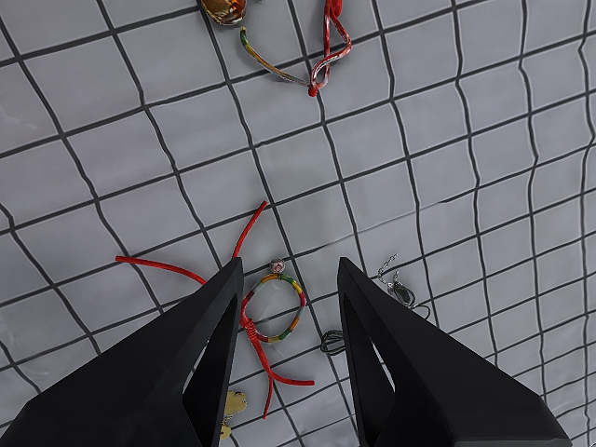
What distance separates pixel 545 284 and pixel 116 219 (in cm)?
32.8

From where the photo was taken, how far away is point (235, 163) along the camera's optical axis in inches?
6.31

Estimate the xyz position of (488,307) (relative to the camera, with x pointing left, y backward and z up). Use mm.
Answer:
(-159, -226, -70)

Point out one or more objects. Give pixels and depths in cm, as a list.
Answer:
- red string bracelet (282,379): 20.2 cm
- red cord bracelet (331,8): 14.1 cm
- multicolour string bracelet (276,268): 17.9 cm

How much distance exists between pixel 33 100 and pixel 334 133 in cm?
16.2

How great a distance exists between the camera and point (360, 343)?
98 millimetres

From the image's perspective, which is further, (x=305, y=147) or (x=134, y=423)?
(x=305, y=147)

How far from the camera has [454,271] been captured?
21.3 cm

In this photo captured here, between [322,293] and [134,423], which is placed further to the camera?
[322,293]

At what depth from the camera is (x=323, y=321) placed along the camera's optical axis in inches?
7.90

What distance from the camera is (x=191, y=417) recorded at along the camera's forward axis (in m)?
0.08

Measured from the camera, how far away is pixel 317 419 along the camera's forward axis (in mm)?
223

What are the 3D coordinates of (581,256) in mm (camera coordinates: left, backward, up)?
(-240, -229, -28)

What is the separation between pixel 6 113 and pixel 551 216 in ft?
1.19

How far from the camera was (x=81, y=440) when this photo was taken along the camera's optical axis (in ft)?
0.13

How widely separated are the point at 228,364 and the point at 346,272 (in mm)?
54

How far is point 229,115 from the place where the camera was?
0.509 feet

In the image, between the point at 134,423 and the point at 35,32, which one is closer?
the point at 134,423
